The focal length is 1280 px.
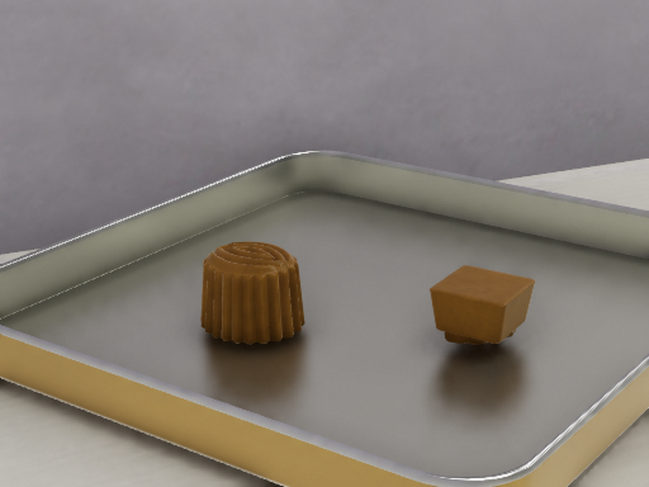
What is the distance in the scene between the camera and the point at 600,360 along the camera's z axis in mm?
341

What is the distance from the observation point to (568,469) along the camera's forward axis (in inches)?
11.08

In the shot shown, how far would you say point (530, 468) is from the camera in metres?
0.262

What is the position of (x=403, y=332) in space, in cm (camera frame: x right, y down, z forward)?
(2.2, 2.5, 35.9)

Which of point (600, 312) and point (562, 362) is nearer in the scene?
point (562, 362)

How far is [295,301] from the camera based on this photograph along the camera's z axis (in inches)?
13.93

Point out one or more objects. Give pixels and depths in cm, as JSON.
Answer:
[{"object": "round caramel brown chocolate", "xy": [252, 294], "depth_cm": 34.6}, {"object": "small caramel square chocolate", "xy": [487, 317], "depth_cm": 33.6}]

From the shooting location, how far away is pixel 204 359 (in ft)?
1.131

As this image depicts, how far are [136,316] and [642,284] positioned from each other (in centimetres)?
15.3

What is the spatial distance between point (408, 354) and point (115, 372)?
8.2 cm

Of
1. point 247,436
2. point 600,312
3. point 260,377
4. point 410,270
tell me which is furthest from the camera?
point 410,270

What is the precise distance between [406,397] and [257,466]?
0.165ft

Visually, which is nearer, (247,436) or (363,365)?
(247,436)

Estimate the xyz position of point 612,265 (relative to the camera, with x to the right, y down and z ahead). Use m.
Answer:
(0.091, 0.007, 0.405)

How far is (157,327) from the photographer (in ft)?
1.196

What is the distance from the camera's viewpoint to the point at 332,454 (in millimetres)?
273

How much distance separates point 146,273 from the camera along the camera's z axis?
40.4 centimetres

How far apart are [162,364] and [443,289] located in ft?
0.254
